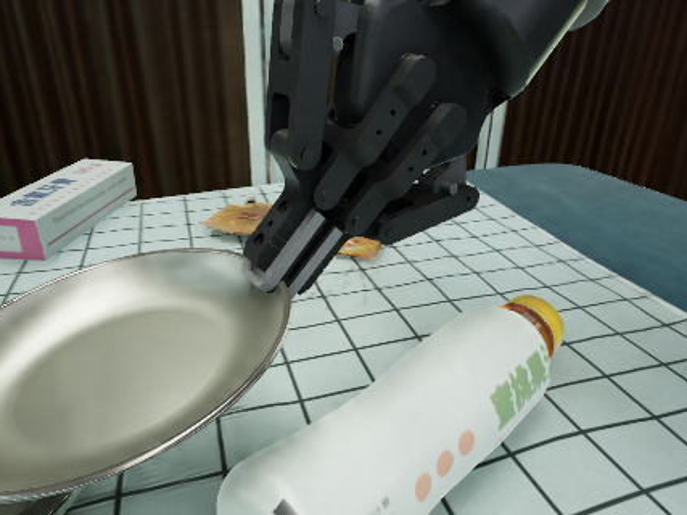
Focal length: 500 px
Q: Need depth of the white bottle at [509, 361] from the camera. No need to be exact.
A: 23 centimetres.
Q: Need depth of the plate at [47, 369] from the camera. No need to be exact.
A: 19 centimetres.
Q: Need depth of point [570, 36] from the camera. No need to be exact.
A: 84 centimetres.
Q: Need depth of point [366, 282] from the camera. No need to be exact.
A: 41 centimetres.
